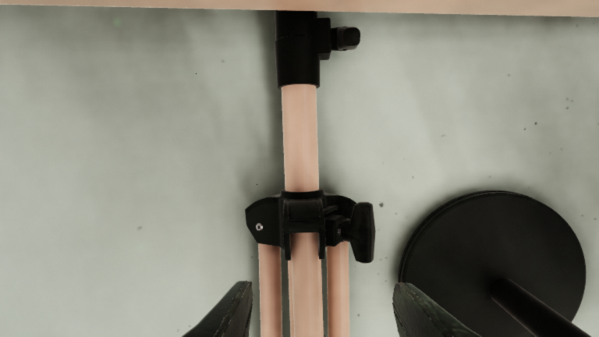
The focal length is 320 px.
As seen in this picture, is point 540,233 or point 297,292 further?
point 540,233

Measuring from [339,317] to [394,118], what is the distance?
125 mm

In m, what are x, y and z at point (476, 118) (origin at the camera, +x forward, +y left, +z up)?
(0.202, -0.111, 0.031)

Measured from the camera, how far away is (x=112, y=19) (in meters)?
0.193

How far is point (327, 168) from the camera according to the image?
0.673 feet

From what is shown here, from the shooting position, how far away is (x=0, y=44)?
19.4 cm

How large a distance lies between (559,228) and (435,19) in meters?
0.149

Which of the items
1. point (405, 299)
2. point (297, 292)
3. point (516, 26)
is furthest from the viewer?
point (516, 26)

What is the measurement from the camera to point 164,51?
0.196 meters

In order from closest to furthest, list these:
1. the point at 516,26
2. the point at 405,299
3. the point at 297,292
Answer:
the point at 405,299, the point at 297,292, the point at 516,26

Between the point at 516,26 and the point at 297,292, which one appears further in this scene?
the point at 516,26

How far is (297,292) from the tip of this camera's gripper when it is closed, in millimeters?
44

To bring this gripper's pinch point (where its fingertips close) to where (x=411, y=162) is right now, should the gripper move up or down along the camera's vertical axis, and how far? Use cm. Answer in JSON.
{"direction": "up", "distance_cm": 4.6}

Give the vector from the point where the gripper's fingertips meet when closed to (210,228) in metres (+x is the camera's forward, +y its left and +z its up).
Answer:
(0.091, 0.066, 0.002)

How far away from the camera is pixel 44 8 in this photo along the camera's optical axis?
192 millimetres

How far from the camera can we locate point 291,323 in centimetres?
18.3

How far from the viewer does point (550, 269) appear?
198 millimetres

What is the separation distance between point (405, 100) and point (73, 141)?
0.209m

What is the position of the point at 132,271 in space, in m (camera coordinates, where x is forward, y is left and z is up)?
(0.212, 0.110, -0.068)

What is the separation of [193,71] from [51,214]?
130 millimetres

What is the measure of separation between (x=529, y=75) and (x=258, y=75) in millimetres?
167

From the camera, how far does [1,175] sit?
0.204 metres

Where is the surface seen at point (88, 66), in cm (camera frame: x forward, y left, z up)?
(19.6, 12.9, 6.2)

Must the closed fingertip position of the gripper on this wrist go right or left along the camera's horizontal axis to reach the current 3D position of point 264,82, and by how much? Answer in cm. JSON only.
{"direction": "left", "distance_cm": 3.0}

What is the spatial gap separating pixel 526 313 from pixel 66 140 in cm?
28.1

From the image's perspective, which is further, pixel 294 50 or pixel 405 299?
pixel 294 50

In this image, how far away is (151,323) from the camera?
0.712 feet
